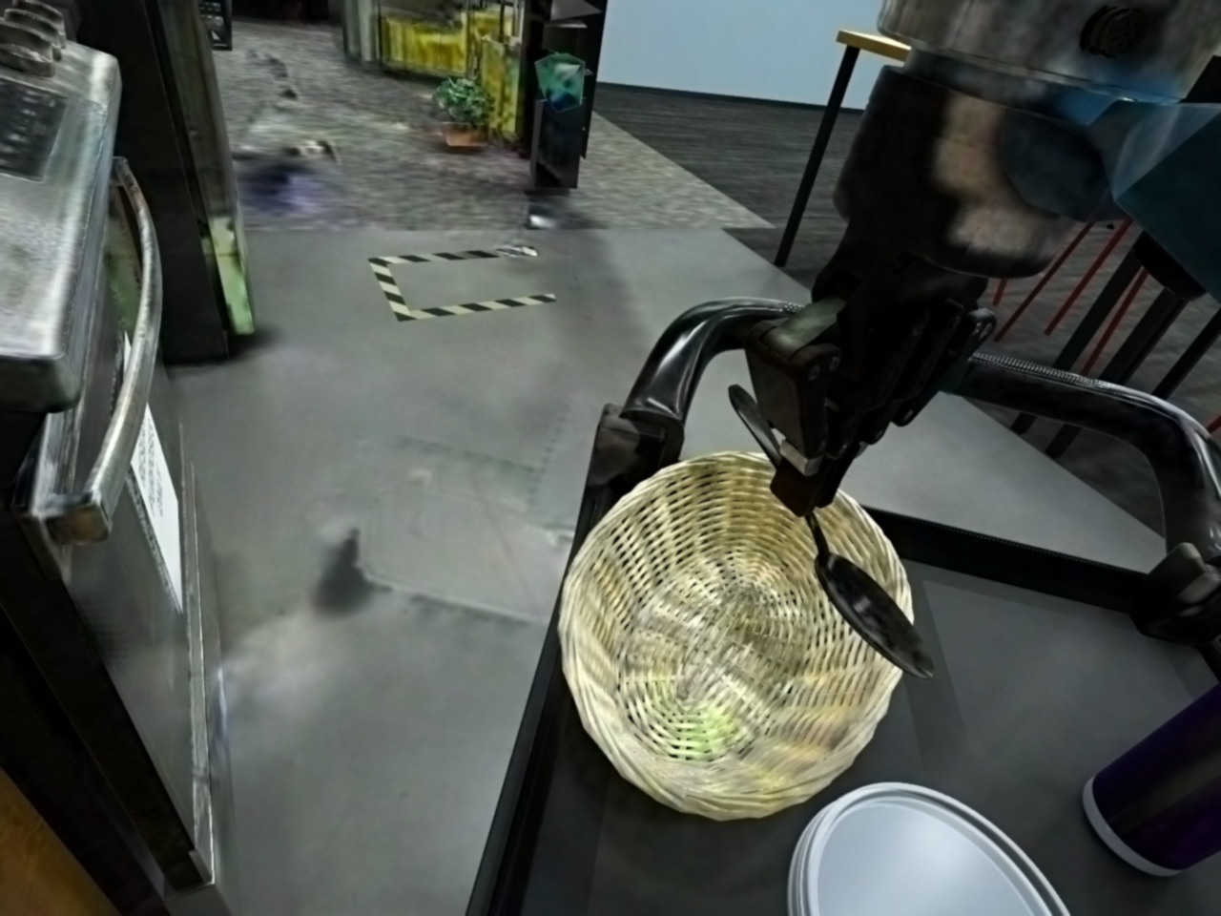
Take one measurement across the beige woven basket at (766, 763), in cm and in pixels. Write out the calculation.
Real size: about 16.7 cm
Edge pixels: (618, 501), (806, 800)
Apparent size = sqrt((806 - 618)^2 + (800 - 501)^2) = 353 px
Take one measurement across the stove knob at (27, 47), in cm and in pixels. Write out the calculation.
Real size: about 4.4 cm
Edge pixels: (27, 26), (27, 73)
Apparent size = 73 - 26 = 47 px
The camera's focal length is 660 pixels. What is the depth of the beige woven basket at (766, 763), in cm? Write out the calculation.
Depth = focal length * real size / apparent size = 660 * 16.7 / 353 = 31.2 cm
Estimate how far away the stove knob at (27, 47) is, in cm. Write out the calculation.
Depth = focal length * real size / apparent size = 660 * 4.4 / 47 = 61.8 cm
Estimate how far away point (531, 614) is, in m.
1.382
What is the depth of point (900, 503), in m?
1.906
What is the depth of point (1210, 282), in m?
0.132
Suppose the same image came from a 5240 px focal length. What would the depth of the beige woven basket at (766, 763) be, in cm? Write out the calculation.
Depth = focal length * real size / apparent size = 5240 * 16.7 / 353 = 247.9 cm
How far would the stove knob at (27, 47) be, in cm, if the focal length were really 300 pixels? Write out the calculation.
Depth = focal length * real size / apparent size = 300 * 4.4 / 47 = 28.1 cm
